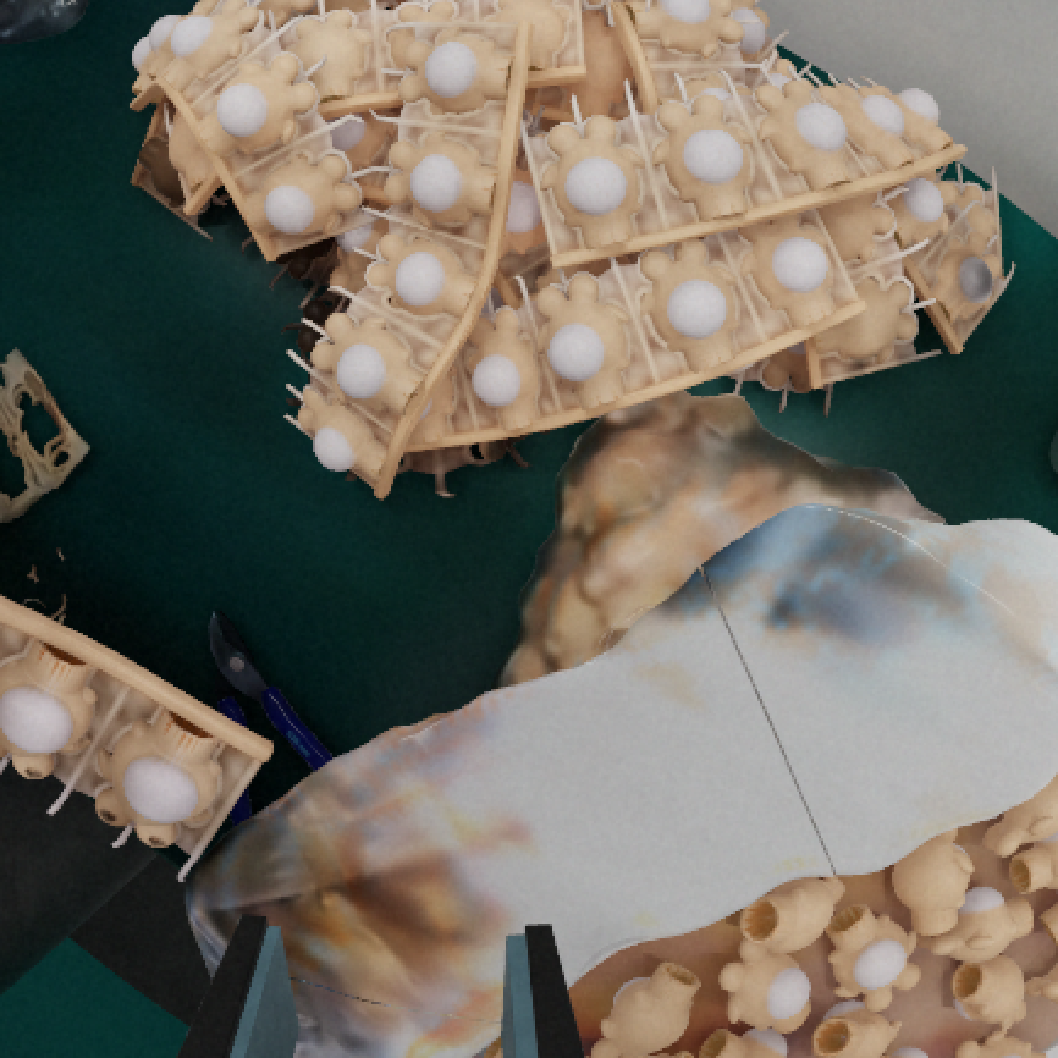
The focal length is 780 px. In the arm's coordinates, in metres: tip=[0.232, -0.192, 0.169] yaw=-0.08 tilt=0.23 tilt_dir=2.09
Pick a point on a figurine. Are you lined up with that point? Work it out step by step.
Figurine: at (856, 939)
Going straight down, the gripper lands at: (474, 758)
Error right in the image ≈ 0.134 m
Error up in the image ≈ -0.080 m
Image right, in the arm's axes = (cos(yaw), sin(yaw)) = (cos(-0.08), sin(-0.08)) = (0.997, -0.080)
Image up, in the arm's axes = (-sin(yaw), cos(yaw)) = (0.080, 0.997)
Move = error right * image right + error up * image up = 0.134 * (0.997, -0.080) + (-0.080) * (0.080, 0.997) = (0.127, -0.090) m
Goal = tip + move = (0.232, -0.192) + (0.127, -0.090) = (0.359, -0.282) m
Distance to move = sqrt(0.127^2 + (-0.090)^2) = 0.156 m
Lined up (within 0.02 m)? 0.156 >= 0.02, so no
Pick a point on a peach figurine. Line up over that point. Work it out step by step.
Peach figurine: at (174, 785)
Going straight down, the gripper lands at: (474, 758)
Error right in the image ≈ -0.072 m
Error up in the image ≈ 0.005 m (measured parallel to the ground, though from here the point appears below the landing spot)
Image right, in the arm's axes = (cos(yaw), sin(yaw)) = (cos(-0.08), sin(-0.08)) = (0.997, -0.080)
Image up, in the arm's axes = (-sin(yaw), cos(yaw)) = (0.080, 0.997)
Move = error right * image right + error up * image up = -0.072 * (0.997, -0.080) + 0.005 * (0.080, 0.997) = (-0.071, 0.011) m
Goal = tip + move = (0.232, -0.192) + (-0.071, 0.011) = (0.161, -0.181) m
Distance to move = sqrt((-0.071)^2 + 0.011^2) = 0.072 m
Lined up before the move (within 0.02 m)? 0.072 >= 0.02, so no
